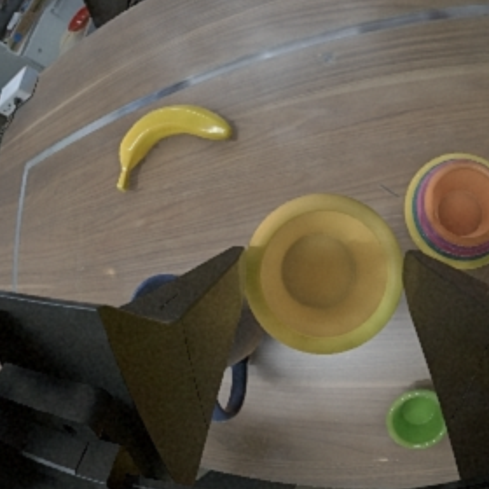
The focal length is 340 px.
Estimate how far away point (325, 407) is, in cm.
28.3
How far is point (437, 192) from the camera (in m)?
0.23
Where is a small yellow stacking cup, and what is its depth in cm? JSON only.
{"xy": [341, 282], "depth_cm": 14.1}
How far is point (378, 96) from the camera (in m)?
0.31
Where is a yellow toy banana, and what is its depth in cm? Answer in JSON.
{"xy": [187, 119], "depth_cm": 35.0}
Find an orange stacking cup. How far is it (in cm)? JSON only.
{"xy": [468, 187], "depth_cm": 23.1}
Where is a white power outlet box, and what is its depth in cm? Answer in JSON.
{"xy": [27, 77], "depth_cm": 57.2}
